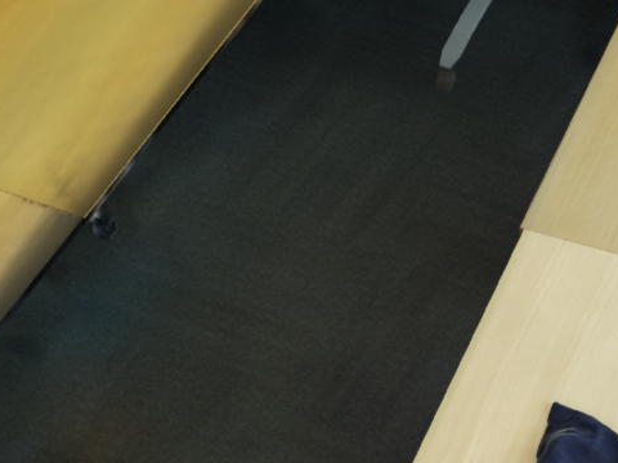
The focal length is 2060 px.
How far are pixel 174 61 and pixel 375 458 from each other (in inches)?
46.23

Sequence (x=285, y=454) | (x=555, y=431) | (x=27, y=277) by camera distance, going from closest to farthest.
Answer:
1. (x=555, y=431)
2. (x=27, y=277)
3. (x=285, y=454)

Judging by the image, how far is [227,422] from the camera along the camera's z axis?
5537mm

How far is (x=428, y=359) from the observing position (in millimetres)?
5665

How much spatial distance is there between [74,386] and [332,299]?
77.1 cm

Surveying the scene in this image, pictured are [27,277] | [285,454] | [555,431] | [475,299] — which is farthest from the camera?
[475,299]

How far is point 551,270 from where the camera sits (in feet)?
15.982

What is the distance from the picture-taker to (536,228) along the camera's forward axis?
4.973 metres

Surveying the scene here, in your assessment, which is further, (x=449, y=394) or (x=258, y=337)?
(x=258, y=337)

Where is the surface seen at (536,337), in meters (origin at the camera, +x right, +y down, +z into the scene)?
(0.521, 0.244, 4.724)

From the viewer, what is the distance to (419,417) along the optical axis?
5.522m

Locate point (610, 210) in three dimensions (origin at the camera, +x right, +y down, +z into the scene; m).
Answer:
(0.734, -0.052, 5.006)

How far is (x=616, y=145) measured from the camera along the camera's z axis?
516.6cm

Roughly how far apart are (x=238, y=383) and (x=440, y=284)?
667mm

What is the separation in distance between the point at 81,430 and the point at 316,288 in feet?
2.633

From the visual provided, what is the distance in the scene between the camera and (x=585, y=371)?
15.247 ft

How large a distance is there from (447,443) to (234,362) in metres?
1.280

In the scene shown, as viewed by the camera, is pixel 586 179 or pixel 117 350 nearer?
pixel 586 179

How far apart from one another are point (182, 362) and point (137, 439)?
0.954ft

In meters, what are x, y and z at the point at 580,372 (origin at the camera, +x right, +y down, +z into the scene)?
(0.612, 0.318, 4.645)

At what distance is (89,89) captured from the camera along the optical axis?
17.627 ft

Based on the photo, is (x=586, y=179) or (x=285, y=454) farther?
(x=285, y=454)

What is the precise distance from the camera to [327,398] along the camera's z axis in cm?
558.3
